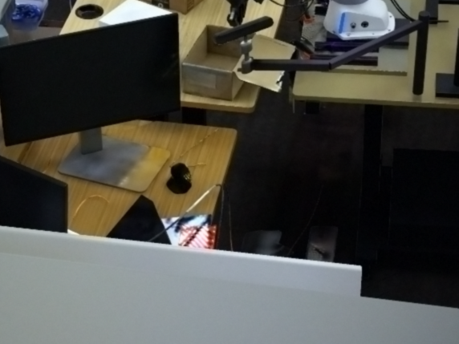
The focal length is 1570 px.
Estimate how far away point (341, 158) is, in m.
5.83
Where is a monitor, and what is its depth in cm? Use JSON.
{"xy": [95, 62], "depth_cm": 438.8}
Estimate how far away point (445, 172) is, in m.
5.39
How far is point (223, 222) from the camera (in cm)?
555.0
